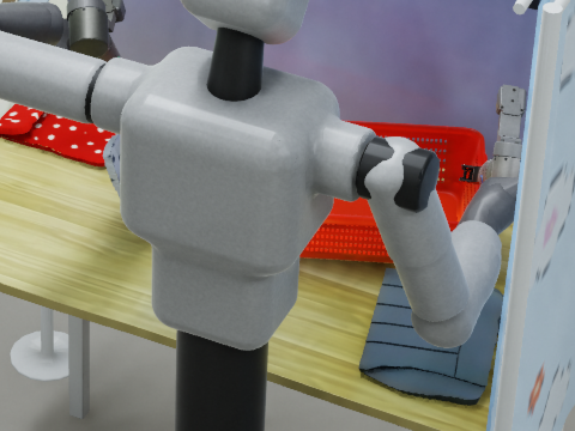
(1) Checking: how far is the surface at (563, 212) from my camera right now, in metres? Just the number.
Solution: 3.94
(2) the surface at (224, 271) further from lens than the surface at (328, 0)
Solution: no
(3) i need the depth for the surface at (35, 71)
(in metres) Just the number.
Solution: 3.77
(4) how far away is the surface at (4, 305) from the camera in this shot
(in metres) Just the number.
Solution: 5.39
